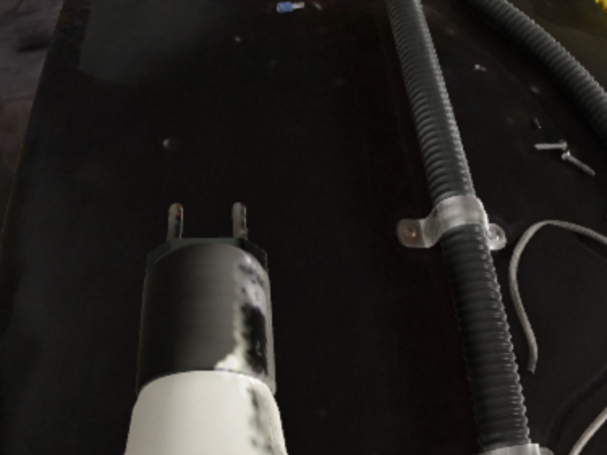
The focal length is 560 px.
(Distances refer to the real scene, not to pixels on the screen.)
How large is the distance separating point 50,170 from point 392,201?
5.99 inches

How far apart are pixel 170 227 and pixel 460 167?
134 mm

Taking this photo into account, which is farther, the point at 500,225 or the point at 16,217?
the point at 500,225

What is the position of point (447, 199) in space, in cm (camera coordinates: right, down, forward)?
(6.0, -1.2, 22.6)

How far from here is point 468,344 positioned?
7.91 inches

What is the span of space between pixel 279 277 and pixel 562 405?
0.130 metres

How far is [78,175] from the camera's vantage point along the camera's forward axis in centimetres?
23.0

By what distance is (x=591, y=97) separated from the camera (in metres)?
0.283

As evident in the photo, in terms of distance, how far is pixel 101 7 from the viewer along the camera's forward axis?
0.293 meters

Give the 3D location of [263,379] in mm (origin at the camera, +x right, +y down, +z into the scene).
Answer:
(-9, 34, 122)

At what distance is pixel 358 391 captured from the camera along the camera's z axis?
7.81 inches

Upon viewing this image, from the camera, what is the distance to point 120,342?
195 millimetres

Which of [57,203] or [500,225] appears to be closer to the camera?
[57,203]

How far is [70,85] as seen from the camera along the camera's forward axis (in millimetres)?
258

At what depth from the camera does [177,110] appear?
25.6 cm

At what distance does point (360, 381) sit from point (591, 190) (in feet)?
0.552

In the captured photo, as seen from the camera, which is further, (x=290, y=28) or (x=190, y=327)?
(x=290, y=28)
